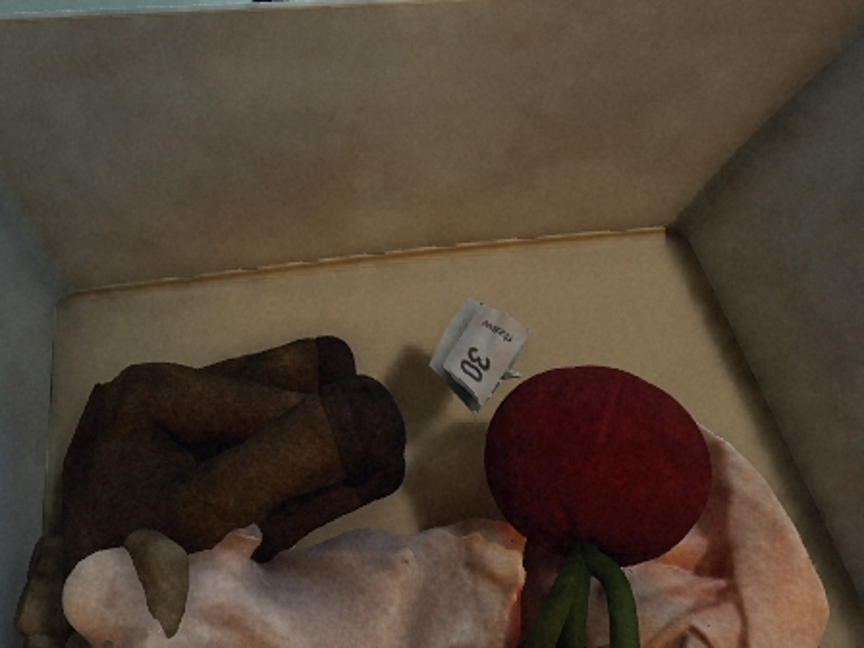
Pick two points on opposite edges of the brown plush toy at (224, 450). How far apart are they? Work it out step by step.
Physical span ≈ 14.8 cm
Endpoints: (27, 579), (354, 367)
Span in the image = sqrt((354 - 27)^2 + (579 - 367)^2) = 390 px
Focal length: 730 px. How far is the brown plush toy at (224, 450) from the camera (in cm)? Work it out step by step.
Depth = focal length * physical span / span in the image = 730 * 14.8 / 390 = 27.7 cm
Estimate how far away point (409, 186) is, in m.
0.343
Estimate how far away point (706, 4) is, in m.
0.284
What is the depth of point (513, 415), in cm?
25.8
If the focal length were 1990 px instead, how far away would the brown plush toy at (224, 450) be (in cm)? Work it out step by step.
Depth = focal length * physical span / span in the image = 1990 * 14.8 / 390 = 75.5 cm
